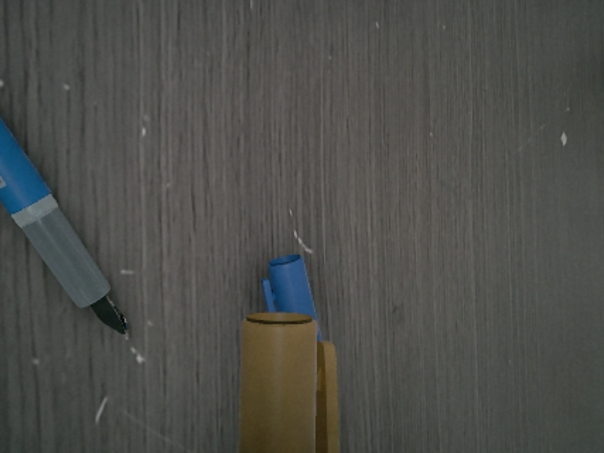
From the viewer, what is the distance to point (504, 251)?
11.52 inches

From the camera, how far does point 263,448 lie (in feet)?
0.291

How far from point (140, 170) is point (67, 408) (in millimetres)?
72

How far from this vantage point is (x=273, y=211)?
0.201 m

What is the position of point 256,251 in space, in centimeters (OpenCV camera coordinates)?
(-1.6, 0.9, 19.6)

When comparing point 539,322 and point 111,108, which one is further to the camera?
point 539,322

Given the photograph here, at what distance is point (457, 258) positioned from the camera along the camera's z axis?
0.878 feet

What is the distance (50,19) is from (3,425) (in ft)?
0.366

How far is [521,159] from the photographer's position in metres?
0.305

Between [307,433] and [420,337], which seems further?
[420,337]

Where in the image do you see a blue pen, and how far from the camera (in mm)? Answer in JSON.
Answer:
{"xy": [62, 254], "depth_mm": 145}

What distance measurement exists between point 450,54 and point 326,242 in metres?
0.121

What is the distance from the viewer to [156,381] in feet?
0.562

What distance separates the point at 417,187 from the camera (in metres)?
0.251

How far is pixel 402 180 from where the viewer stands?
0.244 meters

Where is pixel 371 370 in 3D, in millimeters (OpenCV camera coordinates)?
(29, 60, 230)

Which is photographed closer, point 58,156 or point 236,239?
point 58,156

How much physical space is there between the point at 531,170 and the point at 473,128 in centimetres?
5.7
